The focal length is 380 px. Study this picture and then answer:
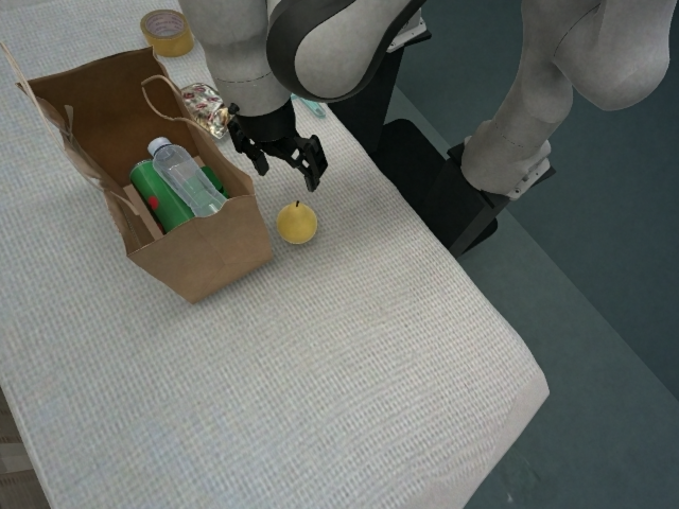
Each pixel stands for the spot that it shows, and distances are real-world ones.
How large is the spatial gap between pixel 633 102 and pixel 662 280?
1569 millimetres

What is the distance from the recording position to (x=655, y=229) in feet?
5.728

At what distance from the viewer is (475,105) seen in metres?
1.961

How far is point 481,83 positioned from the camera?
2.035 m

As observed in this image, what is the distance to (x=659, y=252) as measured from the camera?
169.3 centimetres

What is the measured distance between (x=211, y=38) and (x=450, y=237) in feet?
2.480

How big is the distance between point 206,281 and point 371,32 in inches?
18.00

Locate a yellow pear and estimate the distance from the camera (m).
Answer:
(295, 226), 0.677 m

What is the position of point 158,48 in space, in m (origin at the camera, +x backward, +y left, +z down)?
(-0.876, 0.398, -0.456)

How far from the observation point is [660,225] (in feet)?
5.773

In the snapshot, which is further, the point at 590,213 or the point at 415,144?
the point at 590,213

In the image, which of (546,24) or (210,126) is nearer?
(546,24)

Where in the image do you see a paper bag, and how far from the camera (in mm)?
(102, 99), 598 mm

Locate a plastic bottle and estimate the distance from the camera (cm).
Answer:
[204,198], 64.3 cm

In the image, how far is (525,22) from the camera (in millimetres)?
592

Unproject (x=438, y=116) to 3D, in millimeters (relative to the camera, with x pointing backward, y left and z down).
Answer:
(-1903, -505, -700)

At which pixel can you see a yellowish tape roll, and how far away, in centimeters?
[169,47], 87.3 centimeters

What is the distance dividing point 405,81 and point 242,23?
1802mm

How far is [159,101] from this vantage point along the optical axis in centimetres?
66.3

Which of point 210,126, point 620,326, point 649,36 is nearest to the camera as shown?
point 649,36

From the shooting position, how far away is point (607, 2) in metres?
0.458
